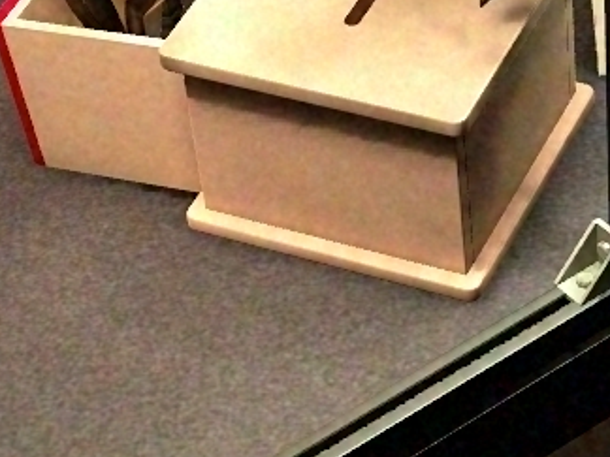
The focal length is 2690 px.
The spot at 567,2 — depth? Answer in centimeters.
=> around 126 cm
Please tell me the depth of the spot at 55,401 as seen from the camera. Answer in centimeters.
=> around 120 cm
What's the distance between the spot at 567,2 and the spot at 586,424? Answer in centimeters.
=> around 20 cm
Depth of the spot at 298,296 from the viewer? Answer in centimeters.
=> around 124 cm
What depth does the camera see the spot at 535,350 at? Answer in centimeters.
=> around 119 cm
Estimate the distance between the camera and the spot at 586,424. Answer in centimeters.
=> around 128 cm
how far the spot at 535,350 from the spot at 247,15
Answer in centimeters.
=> around 20 cm
